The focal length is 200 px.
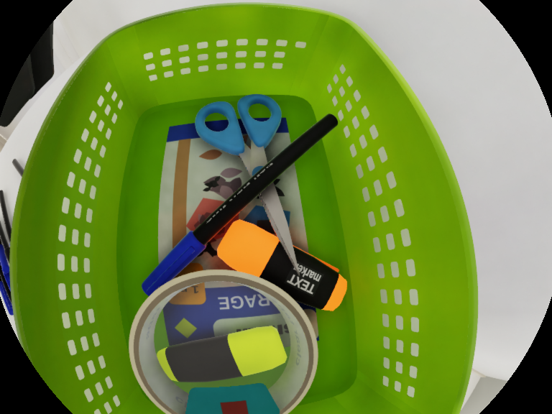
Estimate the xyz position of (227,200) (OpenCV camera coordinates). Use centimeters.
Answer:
(-2.4, -0.3, 9.8)

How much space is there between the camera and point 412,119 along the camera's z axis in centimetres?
6.4

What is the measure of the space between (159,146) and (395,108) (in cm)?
14.7

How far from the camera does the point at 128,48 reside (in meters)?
0.078

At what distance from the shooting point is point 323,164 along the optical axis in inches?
5.18

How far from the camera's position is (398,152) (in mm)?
73

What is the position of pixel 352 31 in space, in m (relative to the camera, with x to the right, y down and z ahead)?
(0.047, -0.109, 0.083)

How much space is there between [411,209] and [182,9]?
0.557 ft

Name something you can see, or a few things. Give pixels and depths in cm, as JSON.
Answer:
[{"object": "blue handled scissors", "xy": [236, 145], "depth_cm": 11.5}, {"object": "tape roll", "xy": [194, 338], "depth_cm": 6.5}]

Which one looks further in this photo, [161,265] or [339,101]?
[339,101]

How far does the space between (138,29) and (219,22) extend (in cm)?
5.6

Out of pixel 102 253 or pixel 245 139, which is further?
pixel 245 139

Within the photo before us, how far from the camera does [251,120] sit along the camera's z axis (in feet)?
0.409

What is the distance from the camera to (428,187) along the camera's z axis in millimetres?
60

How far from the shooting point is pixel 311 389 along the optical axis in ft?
0.289

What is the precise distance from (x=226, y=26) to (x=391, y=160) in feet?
0.412

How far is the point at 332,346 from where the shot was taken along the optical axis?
0.099 meters

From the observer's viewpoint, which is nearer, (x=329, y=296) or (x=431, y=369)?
(x=431, y=369)
